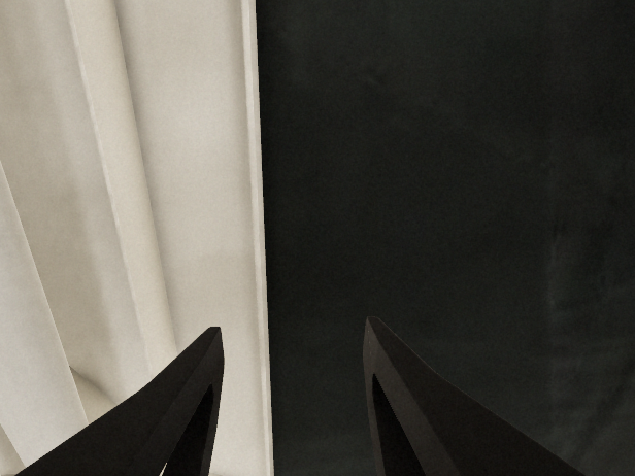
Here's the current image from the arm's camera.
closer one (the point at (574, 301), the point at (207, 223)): the point at (207, 223)
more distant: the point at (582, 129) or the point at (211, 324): the point at (211, 324)
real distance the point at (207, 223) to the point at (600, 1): 20 centimeters
